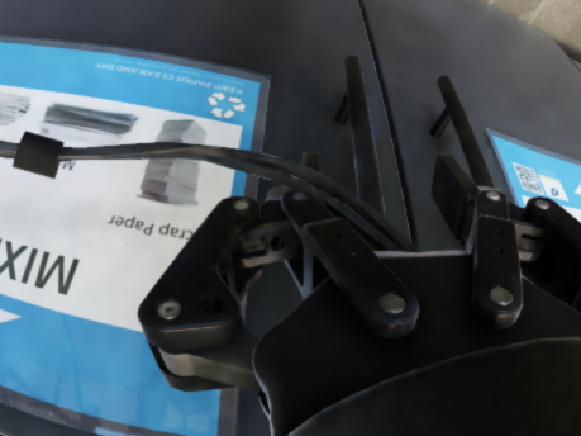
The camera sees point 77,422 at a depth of 12 cm.
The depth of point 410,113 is 28 cm.
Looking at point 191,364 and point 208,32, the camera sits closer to point 191,364.
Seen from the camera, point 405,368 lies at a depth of 7 cm.
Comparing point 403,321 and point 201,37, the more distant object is point 201,37.
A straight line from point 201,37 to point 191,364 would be 26 cm long.
